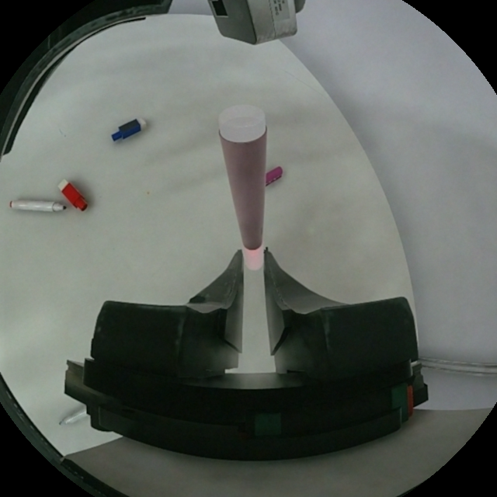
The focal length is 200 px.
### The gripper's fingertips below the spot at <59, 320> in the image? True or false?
False.

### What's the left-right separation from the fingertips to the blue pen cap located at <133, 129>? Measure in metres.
Left 0.125m.

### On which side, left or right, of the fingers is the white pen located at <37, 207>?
Left.

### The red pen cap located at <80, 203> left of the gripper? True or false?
True.

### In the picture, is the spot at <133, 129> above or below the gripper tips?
Above.

